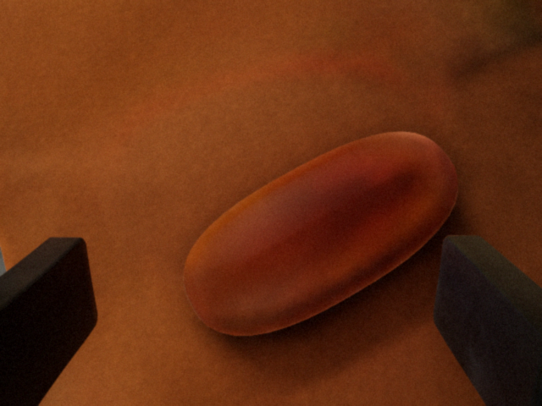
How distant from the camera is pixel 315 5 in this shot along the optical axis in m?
0.17

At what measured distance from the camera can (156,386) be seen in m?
0.13

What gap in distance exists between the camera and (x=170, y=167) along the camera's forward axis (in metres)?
0.15

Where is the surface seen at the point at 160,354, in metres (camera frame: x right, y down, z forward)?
(-0.033, 0.046, 0.129)

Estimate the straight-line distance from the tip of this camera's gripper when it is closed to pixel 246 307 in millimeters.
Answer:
15

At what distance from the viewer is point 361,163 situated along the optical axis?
12.2 centimetres

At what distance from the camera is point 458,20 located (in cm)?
16.0

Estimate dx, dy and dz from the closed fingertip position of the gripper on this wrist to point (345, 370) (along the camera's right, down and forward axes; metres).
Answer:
(0.023, 0.033, 0.017)

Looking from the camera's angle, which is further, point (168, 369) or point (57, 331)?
point (168, 369)

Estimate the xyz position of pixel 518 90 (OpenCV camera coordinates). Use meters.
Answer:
(0.085, -0.038, 0.147)

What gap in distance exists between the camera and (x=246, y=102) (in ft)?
0.51

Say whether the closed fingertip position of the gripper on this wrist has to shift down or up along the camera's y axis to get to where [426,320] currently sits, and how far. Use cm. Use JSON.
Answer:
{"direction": "down", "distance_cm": 2.0}

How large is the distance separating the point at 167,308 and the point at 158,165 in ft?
0.16

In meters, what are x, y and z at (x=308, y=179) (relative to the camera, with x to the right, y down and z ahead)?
(0.011, -0.007, 0.122)

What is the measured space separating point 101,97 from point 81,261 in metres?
0.09

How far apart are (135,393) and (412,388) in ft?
0.26

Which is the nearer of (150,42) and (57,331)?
(57,331)

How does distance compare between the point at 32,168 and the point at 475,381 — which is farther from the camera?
the point at 32,168

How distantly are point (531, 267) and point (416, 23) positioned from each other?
9.6 centimetres

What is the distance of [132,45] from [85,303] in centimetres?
11.7

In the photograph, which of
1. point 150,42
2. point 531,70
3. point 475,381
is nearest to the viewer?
point 475,381

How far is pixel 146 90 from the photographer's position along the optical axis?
16.3cm

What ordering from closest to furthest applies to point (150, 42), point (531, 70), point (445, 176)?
point (445, 176) < point (531, 70) < point (150, 42)

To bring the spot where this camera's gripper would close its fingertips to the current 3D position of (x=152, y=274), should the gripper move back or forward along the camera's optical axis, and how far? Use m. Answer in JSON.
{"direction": "forward", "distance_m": 0.032}

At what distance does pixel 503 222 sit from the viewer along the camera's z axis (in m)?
0.13

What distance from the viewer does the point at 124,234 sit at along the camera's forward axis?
0.14 meters

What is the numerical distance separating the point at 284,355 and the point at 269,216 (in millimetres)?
42
